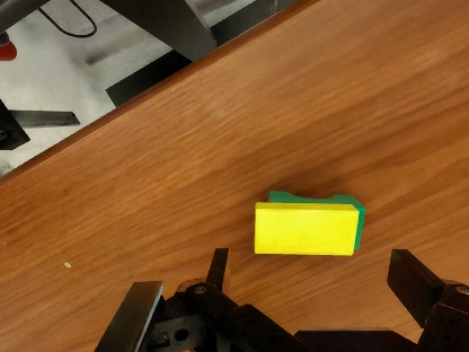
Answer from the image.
how much further forward from the gripper tips to the yellow block seen at (299, 218)
Roughly is fine.

about 1 cm

how much further forward from the gripper tips to the point at (148, 132)
Roughly is fine.

about 6 cm

Left or right: which way must the jaws travel to line up with the point at (148, 132)?

left

